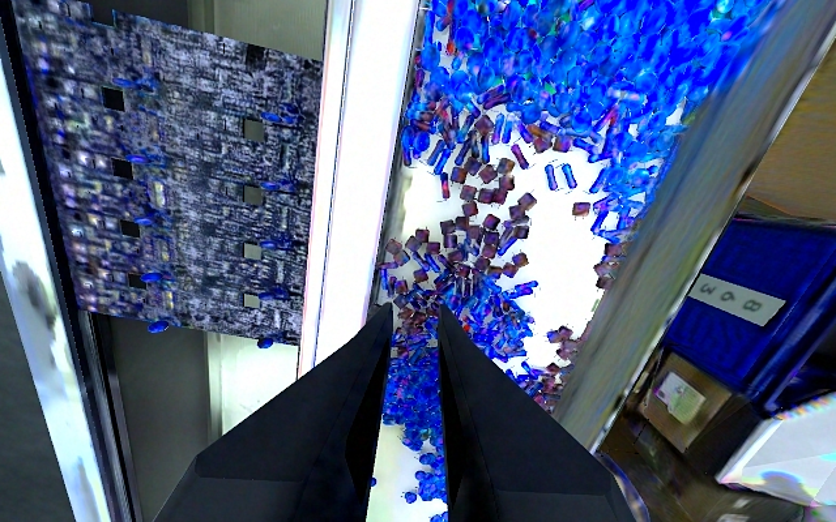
Looking at the image, is the point at (241, 60) situated on the gripper's left or right?
Answer:
left
Is the separation between the point at (56, 210) and the tool tip below 39 cm? (Y/N)
Answer:
Y.
Which direction and how far sideways to align the fingertips with the point at (785, 31) in cm? No need to be exact.
Answer:
right by 18
